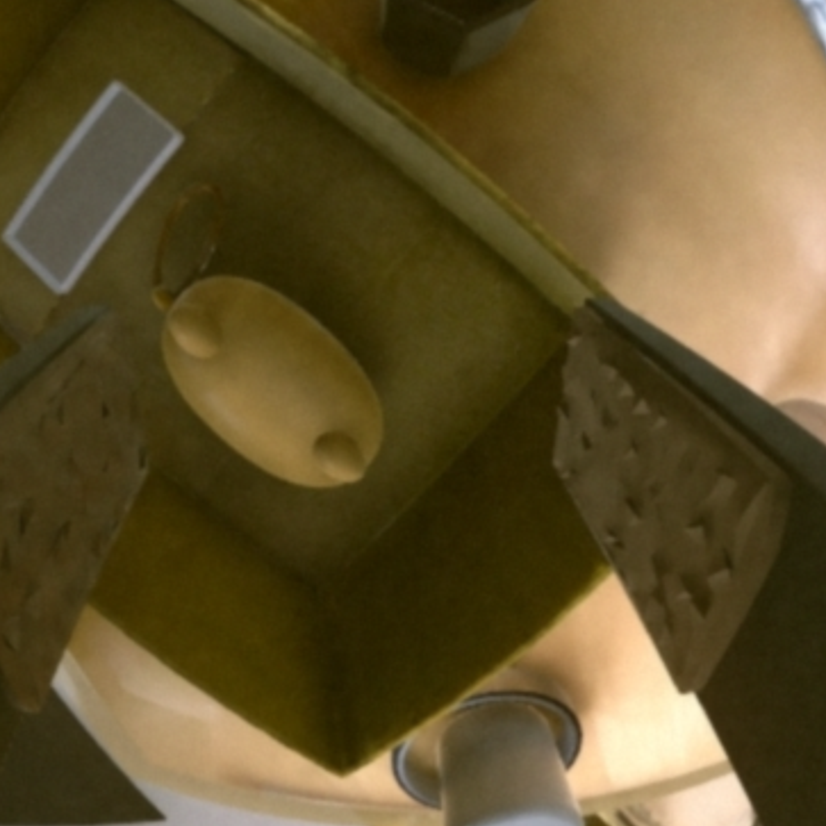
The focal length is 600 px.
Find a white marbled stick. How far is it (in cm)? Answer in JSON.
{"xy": [822, 23], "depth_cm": 15.4}
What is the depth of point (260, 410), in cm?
13.4
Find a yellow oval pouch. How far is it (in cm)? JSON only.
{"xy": [244, 376], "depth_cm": 13.3}
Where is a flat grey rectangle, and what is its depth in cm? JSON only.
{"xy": [83, 174], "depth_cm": 16.4}
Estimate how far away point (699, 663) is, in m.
0.044
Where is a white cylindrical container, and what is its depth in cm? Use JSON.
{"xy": [497, 820], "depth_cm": 16.0}
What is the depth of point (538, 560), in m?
0.138
